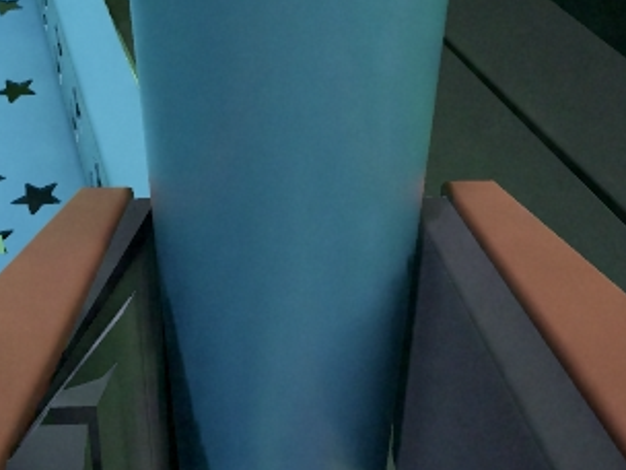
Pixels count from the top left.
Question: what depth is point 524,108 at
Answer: approximately 276mm

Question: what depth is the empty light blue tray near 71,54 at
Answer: approximately 169mm

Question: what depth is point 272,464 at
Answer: approximately 56mm

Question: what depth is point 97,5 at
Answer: approximately 184mm

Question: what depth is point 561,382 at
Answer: approximately 36mm

